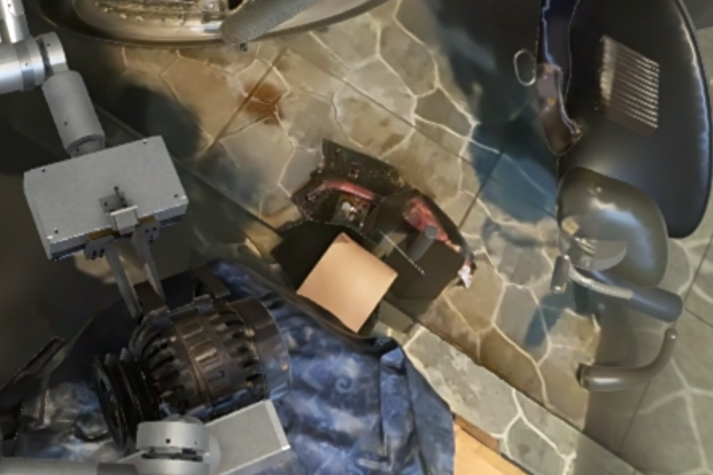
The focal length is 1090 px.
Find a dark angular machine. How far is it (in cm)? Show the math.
Location: (417, 250)
Edges: (302, 212), (468, 280)
Apparent size = sqrt((468 - 302)**2 + (280 - 212)**2) = 179 px
Physical size ~ 29.3 cm
Distance from the camera = focal length * physical size / apparent size = 1090 * 29.3 / 179 = 178.4 cm
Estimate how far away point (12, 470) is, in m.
0.722
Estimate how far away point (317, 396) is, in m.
1.149
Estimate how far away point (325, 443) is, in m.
1.127
